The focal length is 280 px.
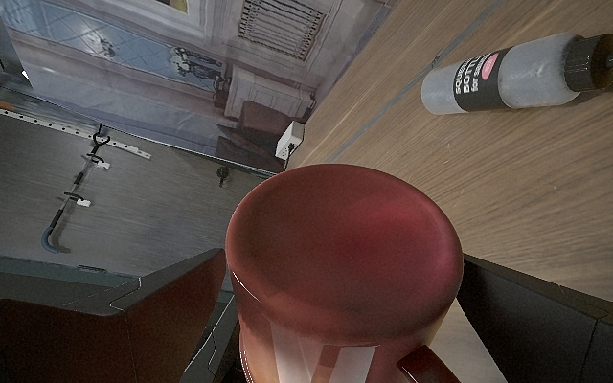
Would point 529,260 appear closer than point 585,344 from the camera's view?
No

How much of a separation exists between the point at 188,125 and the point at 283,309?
1097 millimetres

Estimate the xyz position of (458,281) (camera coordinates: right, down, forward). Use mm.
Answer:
(44, 26, 81)

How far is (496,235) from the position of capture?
0.964ft

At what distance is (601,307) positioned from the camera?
0.198 ft

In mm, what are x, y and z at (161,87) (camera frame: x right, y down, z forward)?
(-454, -325, 876)

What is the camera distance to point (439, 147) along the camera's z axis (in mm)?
400

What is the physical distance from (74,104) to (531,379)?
1295 mm

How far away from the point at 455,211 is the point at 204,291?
0.34 m

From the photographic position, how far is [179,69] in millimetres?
816

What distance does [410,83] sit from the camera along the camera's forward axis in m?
0.51

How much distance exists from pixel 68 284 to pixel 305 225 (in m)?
1.93

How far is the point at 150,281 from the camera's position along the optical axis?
7.2 centimetres

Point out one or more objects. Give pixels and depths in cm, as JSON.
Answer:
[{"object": "white power outlet box", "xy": [285, 152], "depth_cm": 102.0}, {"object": "red cup", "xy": [372, 237], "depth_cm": 9.4}, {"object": "clear grey bottle", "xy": [541, 68], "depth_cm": 24.2}]

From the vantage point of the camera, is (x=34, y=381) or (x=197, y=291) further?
(x=197, y=291)

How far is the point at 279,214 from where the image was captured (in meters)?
0.10

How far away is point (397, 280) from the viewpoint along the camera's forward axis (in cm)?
8.2

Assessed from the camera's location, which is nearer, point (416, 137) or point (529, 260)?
point (529, 260)
